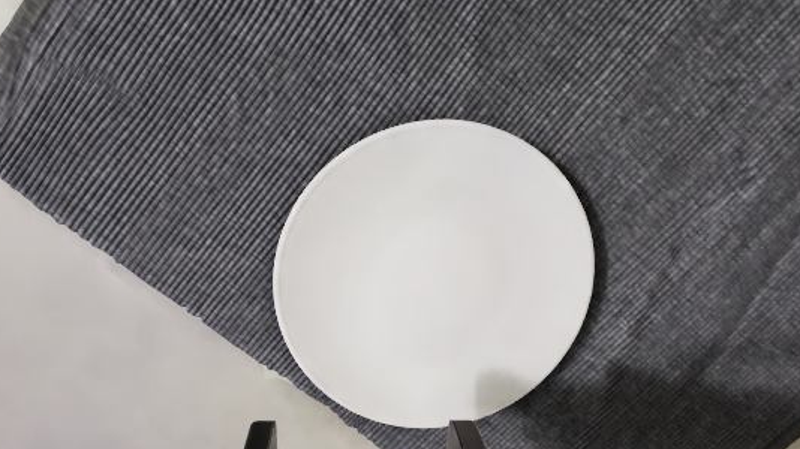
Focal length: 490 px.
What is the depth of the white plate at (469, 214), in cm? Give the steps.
Physical size ≈ 13.9 cm
Opposite edges: (273, 273), (594, 273)
Size in the image = 594 - 273 = 321 px
Distance = focal length · physical size / size in the image = 490 · 13.9 / 321 = 21.2 cm
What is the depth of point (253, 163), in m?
0.210
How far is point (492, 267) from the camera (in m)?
0.219
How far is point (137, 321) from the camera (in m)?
0.234
